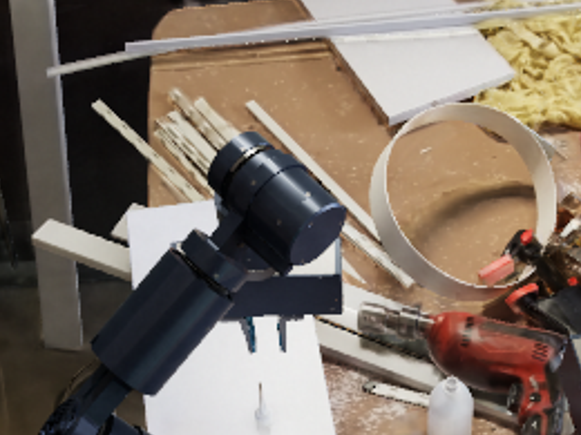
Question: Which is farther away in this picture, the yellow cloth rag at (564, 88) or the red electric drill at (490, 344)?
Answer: the yellow cloth rag

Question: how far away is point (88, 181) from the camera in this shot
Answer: 2.78 metres

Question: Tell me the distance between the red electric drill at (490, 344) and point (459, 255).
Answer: 0.20 metres

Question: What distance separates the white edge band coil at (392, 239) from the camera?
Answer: 1.74 metres

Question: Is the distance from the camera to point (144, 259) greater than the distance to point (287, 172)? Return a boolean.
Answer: true

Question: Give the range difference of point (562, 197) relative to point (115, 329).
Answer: 0.67 metres

